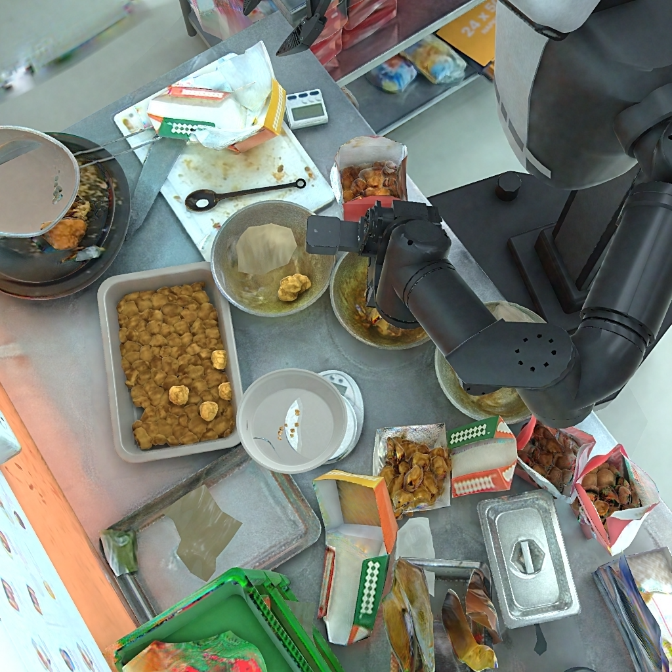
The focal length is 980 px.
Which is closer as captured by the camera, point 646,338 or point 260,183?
point 646,338

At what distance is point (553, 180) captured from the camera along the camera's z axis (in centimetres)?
137.4

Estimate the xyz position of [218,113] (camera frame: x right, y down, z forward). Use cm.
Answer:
(-20.2, -38.3, 168.1)

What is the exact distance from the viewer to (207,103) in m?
1.69

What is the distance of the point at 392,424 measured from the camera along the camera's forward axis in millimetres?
1536

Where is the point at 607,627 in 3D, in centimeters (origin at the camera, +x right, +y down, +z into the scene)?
(39.7, 42.7, 143.2)

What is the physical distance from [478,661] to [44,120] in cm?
198.0

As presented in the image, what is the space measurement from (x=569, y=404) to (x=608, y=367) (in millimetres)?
56

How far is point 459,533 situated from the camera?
1.48 metres

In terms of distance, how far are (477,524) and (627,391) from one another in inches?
41.03

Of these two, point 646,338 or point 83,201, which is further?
point 83,201

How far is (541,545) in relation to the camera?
1.37m

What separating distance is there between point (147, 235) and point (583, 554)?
869 mm

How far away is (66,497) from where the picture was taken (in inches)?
59.42

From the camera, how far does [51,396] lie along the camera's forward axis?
5.125 feet

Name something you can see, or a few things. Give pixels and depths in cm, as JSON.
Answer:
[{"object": "light grey bowl", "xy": [319, 414], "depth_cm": 150.0}, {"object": "open takeout box", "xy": [359, 595], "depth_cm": 140.1}, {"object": "white paper packaging", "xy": [242, 71], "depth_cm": 166.7}, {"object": "white kitchen timer", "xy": [299, 105], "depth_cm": 170.1}, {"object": "fried chicken", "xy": [415, 484], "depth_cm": 143.9}]

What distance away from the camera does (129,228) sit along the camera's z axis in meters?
1.64

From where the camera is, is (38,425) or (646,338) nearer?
(646,338)
